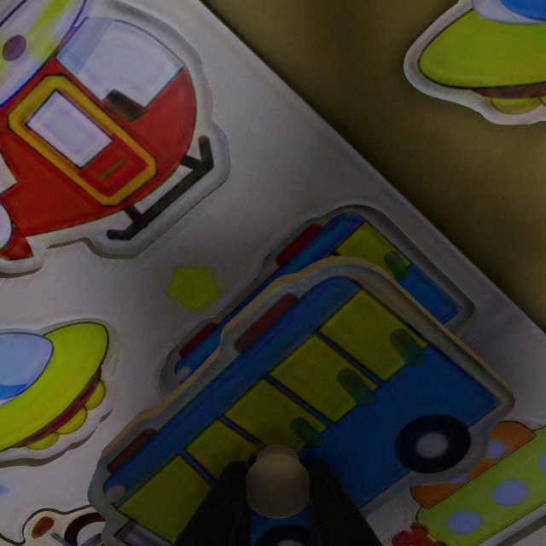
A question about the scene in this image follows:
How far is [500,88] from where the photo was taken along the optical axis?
0.408 feet

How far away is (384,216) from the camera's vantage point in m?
0.14

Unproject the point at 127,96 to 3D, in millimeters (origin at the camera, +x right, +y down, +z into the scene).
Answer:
(-31, -38, 128)

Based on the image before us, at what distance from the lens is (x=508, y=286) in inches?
5.78

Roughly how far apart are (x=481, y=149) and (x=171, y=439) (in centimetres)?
9.0

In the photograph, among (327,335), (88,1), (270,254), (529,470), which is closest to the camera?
(327,335)

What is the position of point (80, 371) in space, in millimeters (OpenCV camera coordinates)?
(-51, 26, 157)

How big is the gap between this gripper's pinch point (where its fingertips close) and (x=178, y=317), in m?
0.05

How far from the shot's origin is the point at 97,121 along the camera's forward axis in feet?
0.43

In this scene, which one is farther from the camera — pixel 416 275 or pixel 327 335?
pixel 416 275

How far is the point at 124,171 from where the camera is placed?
0.441 ft

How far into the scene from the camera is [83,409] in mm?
162

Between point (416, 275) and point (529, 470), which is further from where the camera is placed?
point (529, 470)

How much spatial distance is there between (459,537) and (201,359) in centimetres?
9.6

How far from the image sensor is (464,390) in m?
0.10

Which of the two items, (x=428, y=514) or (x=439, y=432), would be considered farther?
(x=428, y=514)

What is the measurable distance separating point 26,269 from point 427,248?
0.10 meters

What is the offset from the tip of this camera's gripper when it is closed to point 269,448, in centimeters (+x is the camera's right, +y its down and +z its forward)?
(-0.2, -0.7, 0.0)

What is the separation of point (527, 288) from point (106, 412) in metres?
0.11

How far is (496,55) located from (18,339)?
13.1 centimetres

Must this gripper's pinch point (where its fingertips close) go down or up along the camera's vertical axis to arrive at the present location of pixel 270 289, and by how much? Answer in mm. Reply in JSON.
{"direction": "up", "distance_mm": 36}

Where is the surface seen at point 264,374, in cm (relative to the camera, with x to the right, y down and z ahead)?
(-0.1, 1.7, 10.2)

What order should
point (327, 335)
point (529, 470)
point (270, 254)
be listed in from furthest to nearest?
point (529, 470)
point (270, 254)
point (327, 335)

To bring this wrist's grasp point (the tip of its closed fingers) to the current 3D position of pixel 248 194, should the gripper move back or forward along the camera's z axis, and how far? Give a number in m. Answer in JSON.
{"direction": "forward", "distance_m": 0.025}

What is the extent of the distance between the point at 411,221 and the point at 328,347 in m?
0.05

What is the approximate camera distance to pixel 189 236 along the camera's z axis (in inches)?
5.41

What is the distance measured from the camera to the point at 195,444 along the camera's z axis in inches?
4.27
